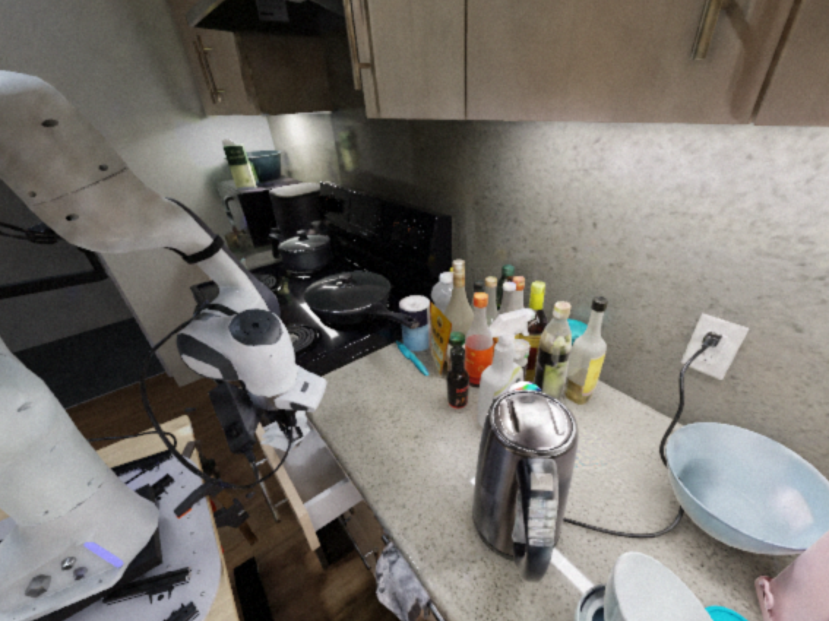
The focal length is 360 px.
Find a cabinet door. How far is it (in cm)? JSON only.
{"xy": [429, 75], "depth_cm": 57.7}
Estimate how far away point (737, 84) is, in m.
0.310
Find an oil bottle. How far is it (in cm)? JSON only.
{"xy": [587, 361], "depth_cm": 76.5}
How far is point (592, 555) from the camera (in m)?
0.568
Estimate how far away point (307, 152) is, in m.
1.737
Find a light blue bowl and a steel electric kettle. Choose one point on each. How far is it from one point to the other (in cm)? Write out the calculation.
Light blue bowl: at (717, 487), depth: about 65.3 cm
Steel electric kettle: at (522, 433), depth: about 47.0 cm
Offset in the image plane: about 42.6 cm
Depth offset = 65.3 - 47.0 = 18.3 cm
Straight-line distance = sqrt(offset in the image plane^2 + depth offset^2) = sqrt(42.6^2 + 18.3^2) = 46.4 cm
